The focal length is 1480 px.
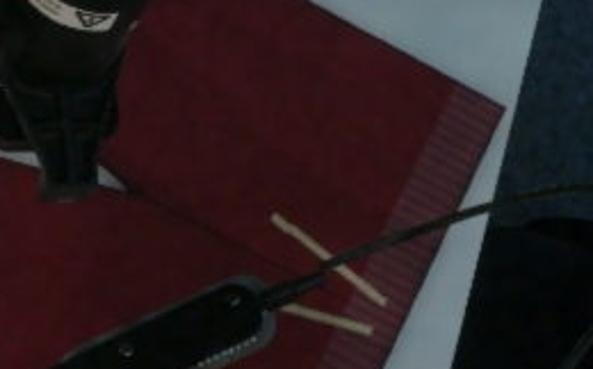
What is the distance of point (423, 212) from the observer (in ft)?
2.660

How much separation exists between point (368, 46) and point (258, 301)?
0.289m

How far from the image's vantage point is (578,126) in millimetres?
1692

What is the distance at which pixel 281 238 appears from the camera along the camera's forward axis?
0.792 metres

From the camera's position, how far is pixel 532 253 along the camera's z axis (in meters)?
1.417

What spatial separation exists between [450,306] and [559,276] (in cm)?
63.6

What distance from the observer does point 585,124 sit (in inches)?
66.72

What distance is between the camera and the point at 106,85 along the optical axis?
61.7cm

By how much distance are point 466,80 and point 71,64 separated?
0.317m

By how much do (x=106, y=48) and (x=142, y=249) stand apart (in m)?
0.212

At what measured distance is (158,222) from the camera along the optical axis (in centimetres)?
78.2

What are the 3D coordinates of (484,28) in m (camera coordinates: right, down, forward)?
(0.110, -0.091, 0.858)

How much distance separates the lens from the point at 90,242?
2.532 ft

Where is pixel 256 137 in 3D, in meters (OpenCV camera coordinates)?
(-0.021, -0.025, 0.806)

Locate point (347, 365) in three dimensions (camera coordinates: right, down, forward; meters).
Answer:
(0.027, 0.095, 0.778)

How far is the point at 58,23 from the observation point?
1.814 feet
